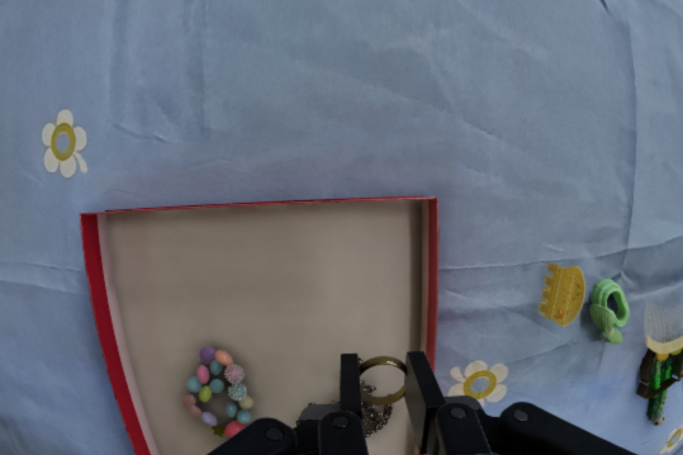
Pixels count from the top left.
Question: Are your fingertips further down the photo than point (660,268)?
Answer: Yes.

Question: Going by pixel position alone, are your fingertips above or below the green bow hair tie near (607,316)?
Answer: Below.

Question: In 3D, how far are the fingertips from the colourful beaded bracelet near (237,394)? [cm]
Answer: Approx. 12 cm.

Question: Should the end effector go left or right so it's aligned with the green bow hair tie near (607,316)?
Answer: Right.

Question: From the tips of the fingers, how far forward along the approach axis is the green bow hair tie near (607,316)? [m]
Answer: Approx. 0.06 m.

